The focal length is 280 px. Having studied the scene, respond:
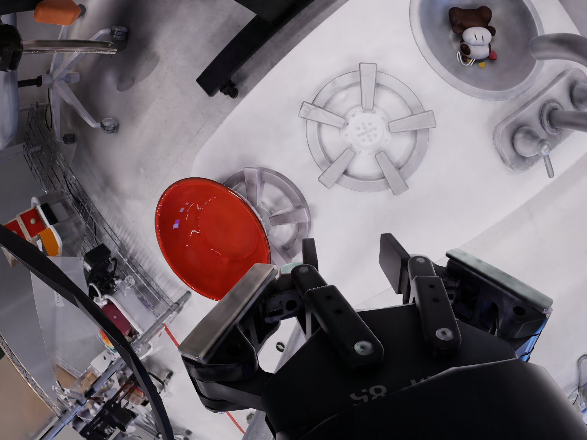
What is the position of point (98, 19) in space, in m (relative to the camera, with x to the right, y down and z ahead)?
(-0.831, -0.853, 0.768)

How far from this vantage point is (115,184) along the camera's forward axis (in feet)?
3.43

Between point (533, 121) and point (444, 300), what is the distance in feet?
0.85

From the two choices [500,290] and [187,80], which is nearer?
[500,290]

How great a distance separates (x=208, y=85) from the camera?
674 millimetres

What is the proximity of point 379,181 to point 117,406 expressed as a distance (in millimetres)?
1860

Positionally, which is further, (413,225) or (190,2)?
(190,2)

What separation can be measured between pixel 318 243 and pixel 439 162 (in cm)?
17.6

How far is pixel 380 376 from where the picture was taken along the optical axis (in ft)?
0.22

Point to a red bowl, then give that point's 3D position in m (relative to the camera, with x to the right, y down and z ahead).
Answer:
(207,245), at (-0.117, 0.035, 0.369)

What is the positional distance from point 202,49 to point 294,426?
918mm

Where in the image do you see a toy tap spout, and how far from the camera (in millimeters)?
[552,49], 104 millimeters

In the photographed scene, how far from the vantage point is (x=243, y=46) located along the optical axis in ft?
1.99

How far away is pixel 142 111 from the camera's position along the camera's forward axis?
86.6 centimetres

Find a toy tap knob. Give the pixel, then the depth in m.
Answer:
(528, 143), 0.190 m

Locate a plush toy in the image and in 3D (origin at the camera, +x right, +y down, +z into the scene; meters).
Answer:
(480, 43), at (0.210, -0.199, 0.221)

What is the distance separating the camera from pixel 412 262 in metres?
0.12

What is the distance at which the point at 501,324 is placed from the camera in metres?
0.08

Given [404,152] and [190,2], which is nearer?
[404,152]

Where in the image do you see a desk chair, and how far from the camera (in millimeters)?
(52, 76), 724 millimeters

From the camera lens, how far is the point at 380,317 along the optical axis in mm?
92

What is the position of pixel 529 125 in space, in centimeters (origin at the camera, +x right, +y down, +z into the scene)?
(24.3, -9.7, 20.4)
